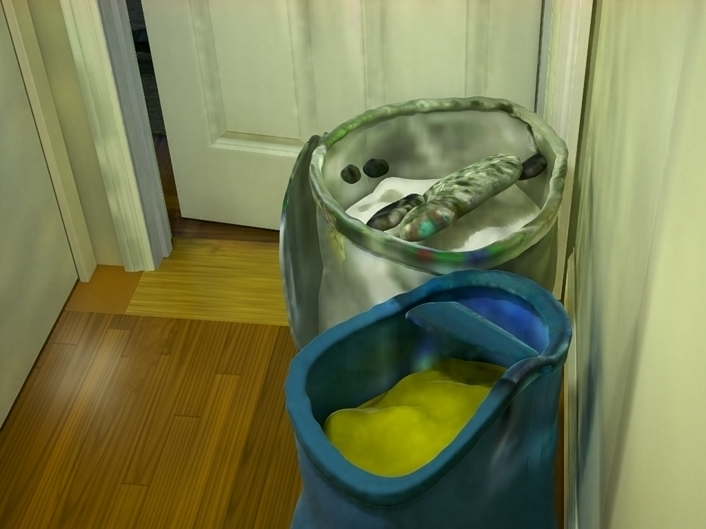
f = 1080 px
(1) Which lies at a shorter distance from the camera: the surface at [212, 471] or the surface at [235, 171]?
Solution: surface at [212, 471]
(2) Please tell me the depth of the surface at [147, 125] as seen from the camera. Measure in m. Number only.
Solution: 2.22
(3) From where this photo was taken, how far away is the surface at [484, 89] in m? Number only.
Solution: 2.08
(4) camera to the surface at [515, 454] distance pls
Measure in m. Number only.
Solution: 1.48
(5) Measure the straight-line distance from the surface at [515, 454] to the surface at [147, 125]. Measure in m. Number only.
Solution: 1.12
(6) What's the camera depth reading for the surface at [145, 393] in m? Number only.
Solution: 2.10
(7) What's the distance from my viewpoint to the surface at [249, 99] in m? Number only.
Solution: 2.24
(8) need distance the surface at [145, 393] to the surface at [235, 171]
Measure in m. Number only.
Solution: 0.55
